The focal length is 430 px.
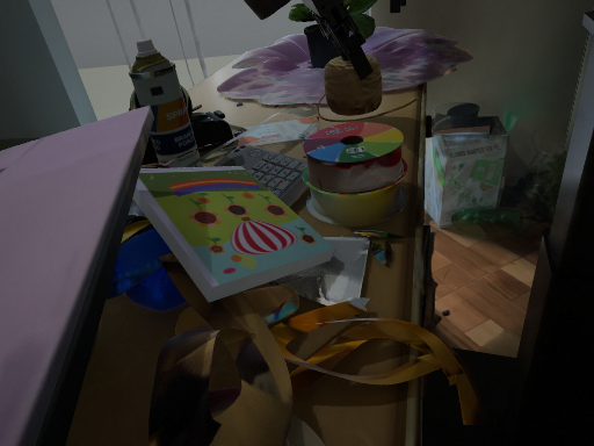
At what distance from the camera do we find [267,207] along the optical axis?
472mm

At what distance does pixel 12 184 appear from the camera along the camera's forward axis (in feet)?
0.98

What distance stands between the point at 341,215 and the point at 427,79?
22.43 inches

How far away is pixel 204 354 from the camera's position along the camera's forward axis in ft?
0.80

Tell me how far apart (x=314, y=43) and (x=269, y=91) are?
8.71 inches

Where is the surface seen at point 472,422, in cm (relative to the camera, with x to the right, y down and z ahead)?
(12.9, 14.6, 31.4)

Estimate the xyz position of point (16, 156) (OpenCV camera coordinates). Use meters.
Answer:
(-0.232, -0.055, 0.355)

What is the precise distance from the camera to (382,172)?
475 millimetres

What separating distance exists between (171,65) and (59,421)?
50.6cm

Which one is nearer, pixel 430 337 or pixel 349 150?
pixel 430 337

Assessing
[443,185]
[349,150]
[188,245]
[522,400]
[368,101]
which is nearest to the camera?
[188,245]

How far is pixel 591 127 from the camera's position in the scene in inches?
21.80

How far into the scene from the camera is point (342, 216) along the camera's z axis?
507mm

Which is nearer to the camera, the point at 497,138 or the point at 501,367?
the point at 501,367

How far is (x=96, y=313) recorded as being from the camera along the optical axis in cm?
17.6

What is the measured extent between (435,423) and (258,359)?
0.98 meters

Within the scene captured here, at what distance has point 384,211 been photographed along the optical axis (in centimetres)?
50.8
